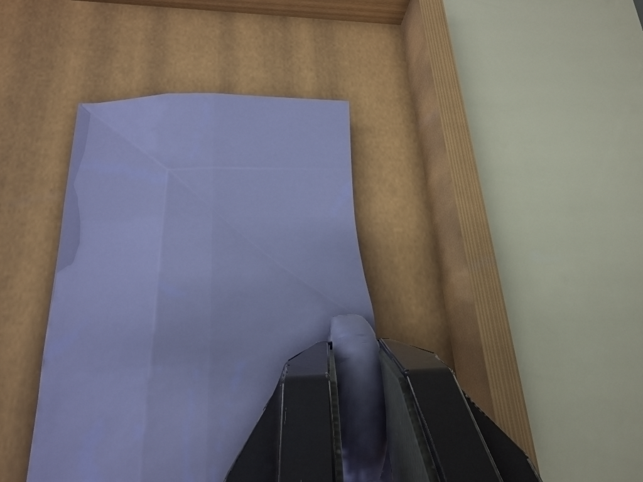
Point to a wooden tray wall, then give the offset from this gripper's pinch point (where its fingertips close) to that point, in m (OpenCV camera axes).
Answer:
(480,326), offset (0.031, -0.003, 0.012)

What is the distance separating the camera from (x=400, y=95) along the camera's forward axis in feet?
0.55

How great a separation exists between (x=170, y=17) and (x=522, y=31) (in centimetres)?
13.2

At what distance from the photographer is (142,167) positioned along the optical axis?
0.13 meters

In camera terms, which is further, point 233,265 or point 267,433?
point 233,265

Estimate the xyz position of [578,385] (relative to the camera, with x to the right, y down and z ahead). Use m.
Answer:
(0.073, 0.041, 0.147)

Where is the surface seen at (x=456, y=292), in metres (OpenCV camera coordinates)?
(0.035, 0.014, 0.135)

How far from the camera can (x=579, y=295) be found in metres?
0.16

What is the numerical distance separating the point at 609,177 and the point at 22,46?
19.4 cm

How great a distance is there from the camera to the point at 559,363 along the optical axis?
14.9 centimetres

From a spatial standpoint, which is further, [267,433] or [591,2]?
[591,2]

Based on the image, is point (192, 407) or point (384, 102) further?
point (384, 102)

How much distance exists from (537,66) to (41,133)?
0.17m

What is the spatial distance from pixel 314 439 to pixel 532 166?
14.0 cm

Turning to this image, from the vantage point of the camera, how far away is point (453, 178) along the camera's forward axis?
0.14 metres

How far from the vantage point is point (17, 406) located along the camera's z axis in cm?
11.6

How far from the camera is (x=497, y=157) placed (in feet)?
0.57

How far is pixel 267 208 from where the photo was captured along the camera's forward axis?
0.433 feet
